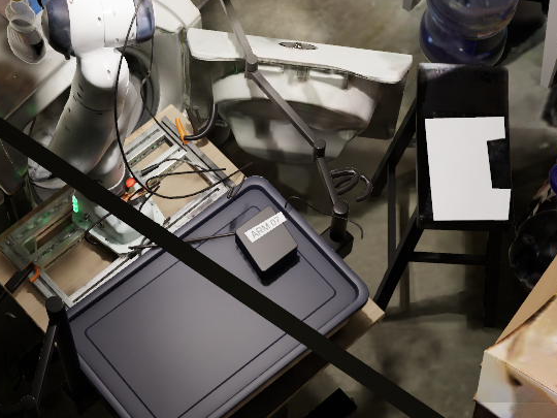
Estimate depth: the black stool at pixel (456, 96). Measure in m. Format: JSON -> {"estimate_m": 3.71}
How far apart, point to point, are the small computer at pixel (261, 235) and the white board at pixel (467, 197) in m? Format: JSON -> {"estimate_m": 0.67}
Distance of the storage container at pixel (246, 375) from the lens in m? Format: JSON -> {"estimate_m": 3.04}
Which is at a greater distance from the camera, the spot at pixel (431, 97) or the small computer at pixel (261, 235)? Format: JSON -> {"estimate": "spot at pixel (431, 97)"}
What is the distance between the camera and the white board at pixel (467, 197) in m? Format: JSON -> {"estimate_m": 3.57}
